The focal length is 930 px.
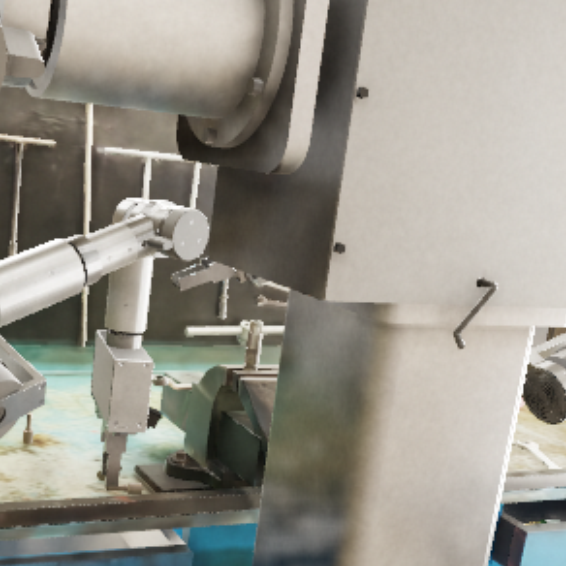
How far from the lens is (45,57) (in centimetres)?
53.7

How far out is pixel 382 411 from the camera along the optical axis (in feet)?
2.16

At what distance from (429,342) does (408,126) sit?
0.15m

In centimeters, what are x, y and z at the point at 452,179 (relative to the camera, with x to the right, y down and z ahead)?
(10.8, -6.6, 62.9)

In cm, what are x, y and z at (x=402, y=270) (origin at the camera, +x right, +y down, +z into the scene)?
(7.6, -0.7, 62.2)

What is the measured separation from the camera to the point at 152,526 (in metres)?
1.06

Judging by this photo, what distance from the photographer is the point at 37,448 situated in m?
1.23

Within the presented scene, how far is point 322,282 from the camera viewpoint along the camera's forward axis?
0.60m

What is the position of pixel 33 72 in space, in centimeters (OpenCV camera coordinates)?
(-13.4, -11.2, 49.8)

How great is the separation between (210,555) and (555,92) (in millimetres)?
703

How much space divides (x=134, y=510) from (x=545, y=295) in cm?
55.9

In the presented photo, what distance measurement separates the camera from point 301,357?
2.409ft

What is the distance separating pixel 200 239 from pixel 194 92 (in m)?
0.44

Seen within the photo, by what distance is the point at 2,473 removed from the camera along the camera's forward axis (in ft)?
3.67

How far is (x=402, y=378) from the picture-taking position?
65.9 cm

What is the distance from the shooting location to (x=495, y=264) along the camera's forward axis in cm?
66.1
